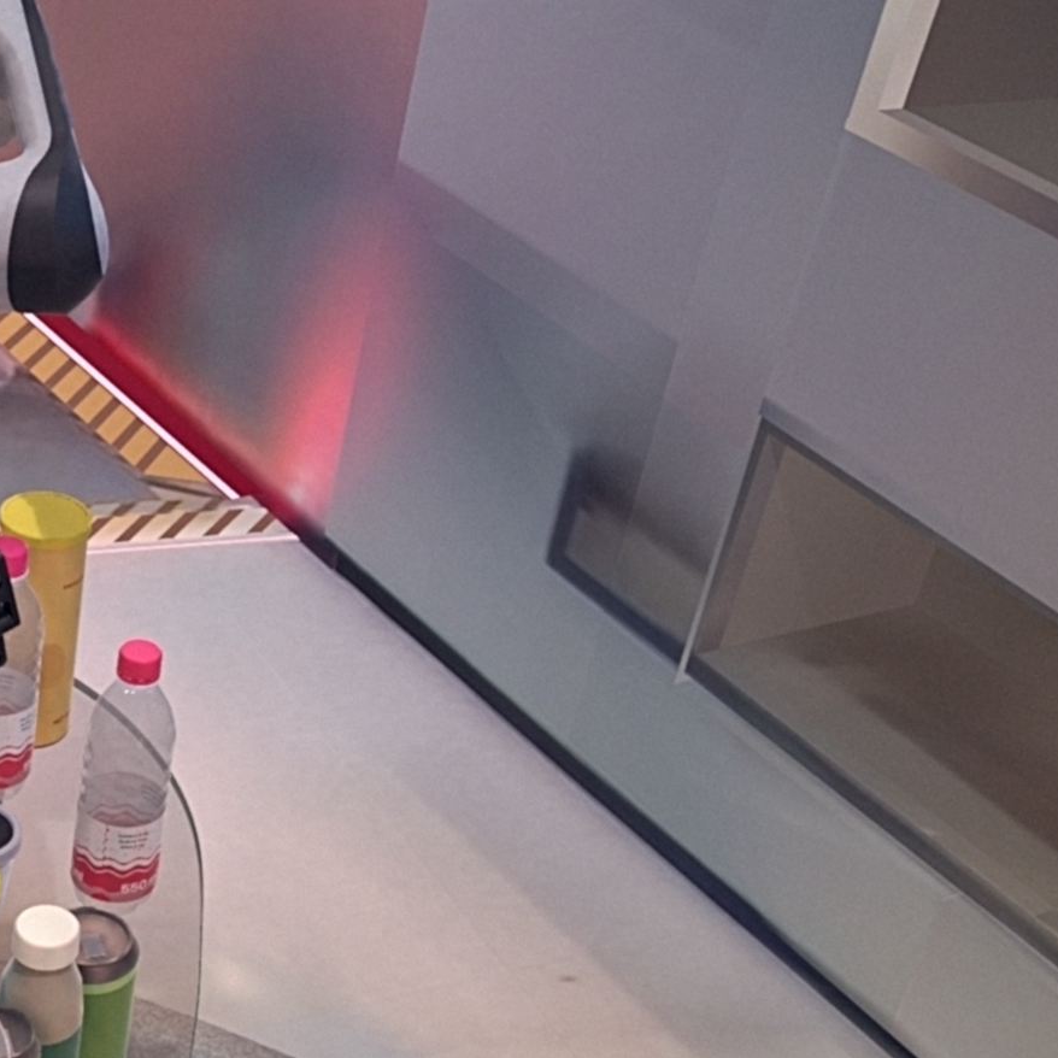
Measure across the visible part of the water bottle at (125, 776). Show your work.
Real size ≈ 6.2 cm
Edges: (80, 771), (168, 782)
Size in pixels = √((168 - 80)² + (782 - 771)²) = 89 px
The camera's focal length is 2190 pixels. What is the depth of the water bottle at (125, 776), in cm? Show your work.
Depth = focal length · real size / size in pixels = 2190 · 6.2 / 89 = 152.6 cm
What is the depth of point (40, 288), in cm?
139.6
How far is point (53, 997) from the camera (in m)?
1.34
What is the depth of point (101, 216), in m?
1.42
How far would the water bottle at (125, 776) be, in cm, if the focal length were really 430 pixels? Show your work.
Depth = focal length · real size / size in pixels = 430 · 6.2 / 89 = 30.0 cm
